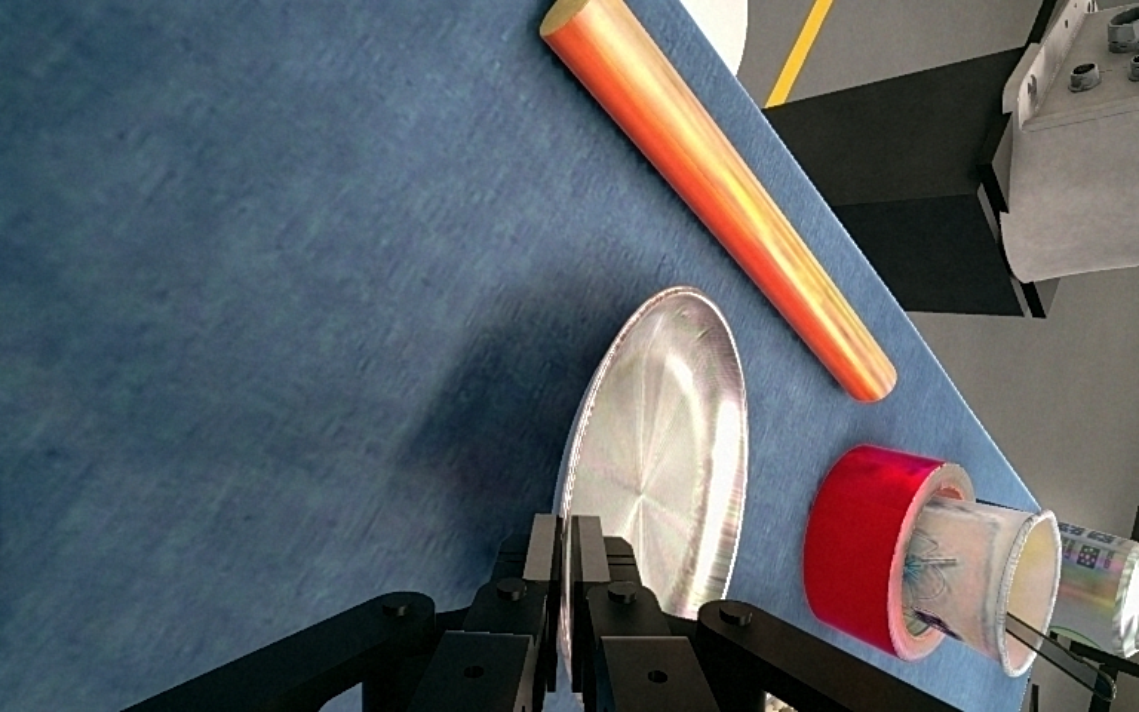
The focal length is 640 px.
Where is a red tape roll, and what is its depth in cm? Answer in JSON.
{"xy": [844, 537], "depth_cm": 30.7}
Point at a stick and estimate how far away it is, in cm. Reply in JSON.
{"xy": [832, 330], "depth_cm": 27.9}
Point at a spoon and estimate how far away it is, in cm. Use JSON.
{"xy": [1071, 662], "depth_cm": 23.8}
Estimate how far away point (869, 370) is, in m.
0.30
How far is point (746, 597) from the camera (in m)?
0.30
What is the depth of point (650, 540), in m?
0.22
